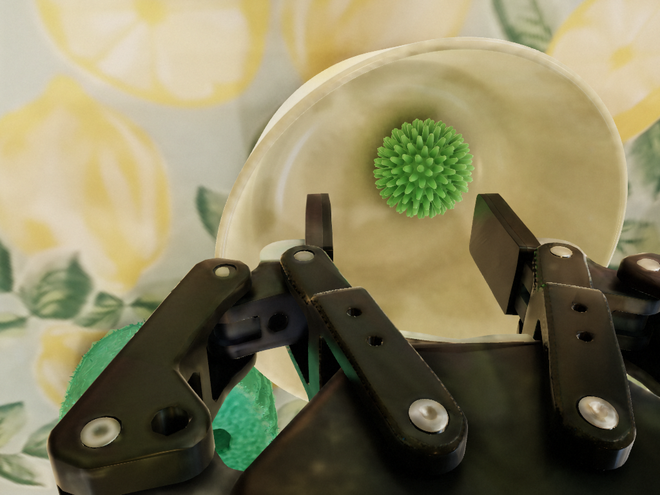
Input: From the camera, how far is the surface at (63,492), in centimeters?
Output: approximately 8.3 centimeters
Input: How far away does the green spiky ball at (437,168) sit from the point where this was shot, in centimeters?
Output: approximately 19.4 centimeters
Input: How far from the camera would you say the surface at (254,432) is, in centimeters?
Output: approximately 24.6 centimeters
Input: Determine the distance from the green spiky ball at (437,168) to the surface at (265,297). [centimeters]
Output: approximately 9.9 centimeters
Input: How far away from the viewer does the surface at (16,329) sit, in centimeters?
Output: approximately 23.6 centimeters
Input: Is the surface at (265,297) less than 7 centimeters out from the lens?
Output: no
